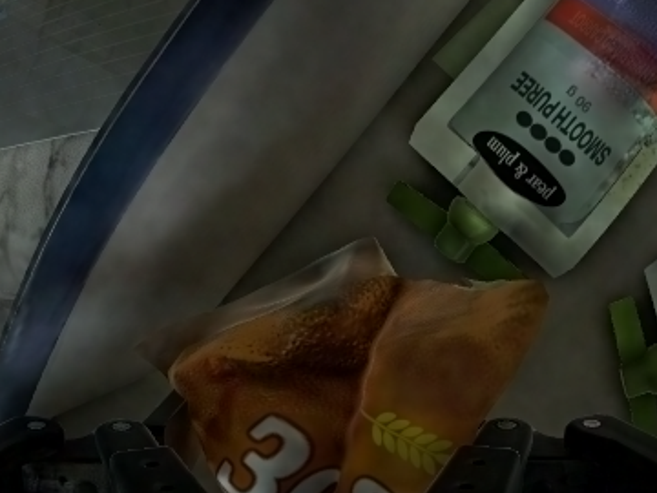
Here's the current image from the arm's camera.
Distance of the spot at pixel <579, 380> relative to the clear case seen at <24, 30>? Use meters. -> In the real scene, the clear case seen at <24, 30> and the spot at pixel <579, 380> are separated by 0.233 m, point to point.
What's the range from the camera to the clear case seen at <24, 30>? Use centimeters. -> From where the picture was taken, the clear case seen at <24, 30> is about 12.7 cm away.
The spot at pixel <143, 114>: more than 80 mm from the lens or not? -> Yes.
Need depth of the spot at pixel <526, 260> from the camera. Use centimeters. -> The depth of the spot at pixel <526, 260> is 18.7 cm.
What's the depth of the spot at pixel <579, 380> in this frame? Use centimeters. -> Looking through the camera, the spot at pixel <579, 380> is about 18.2 cm away.
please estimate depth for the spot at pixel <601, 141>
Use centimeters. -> The spot at pixel <601, 141> has a depth from the camera of 15.7 cm.
